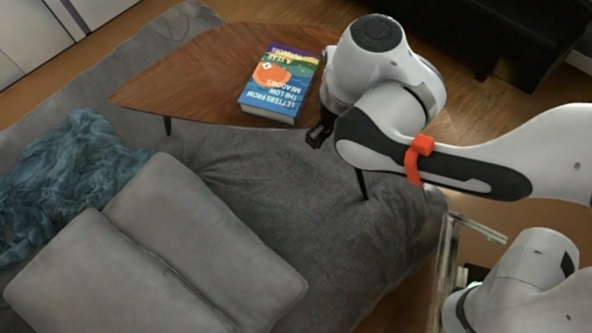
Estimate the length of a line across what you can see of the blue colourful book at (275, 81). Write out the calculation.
True size ≈ 16.8 cm
Edges: (253, 73), (307, 94)
Size in the image = sqrt((307 - 253)^2 + (94 - 73)^2) = 58 px
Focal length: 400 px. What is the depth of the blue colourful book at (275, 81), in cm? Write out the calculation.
Depth = focal length * true size / size in the image = 400 * 16.8 / 58 = 115.9 cm
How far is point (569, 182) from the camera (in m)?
0.416
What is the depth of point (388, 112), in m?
0.541
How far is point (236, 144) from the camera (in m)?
1.617
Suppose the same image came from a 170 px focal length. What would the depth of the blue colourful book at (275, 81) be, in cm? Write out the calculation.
Depth = focal length * true size / size in the image = 170 * 16.8 / 58 = 49.2 cm
